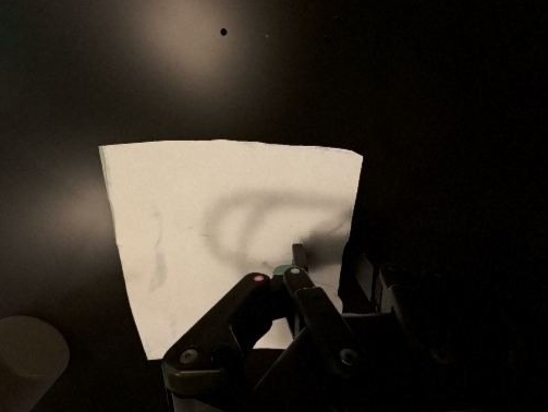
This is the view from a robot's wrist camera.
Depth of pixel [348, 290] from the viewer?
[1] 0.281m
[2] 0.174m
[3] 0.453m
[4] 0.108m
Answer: [2] 0.174m
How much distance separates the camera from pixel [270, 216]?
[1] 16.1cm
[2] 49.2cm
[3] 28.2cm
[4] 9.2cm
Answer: [1] 16.1cm
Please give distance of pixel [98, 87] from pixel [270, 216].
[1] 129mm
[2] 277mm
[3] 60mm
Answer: [1] 129mm
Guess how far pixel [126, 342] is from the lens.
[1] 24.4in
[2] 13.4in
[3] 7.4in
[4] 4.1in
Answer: [3] 7.4in
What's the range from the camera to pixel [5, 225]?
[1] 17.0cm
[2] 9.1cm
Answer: [1] 17.0cm
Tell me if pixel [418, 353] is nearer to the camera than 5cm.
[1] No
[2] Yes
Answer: [1] No
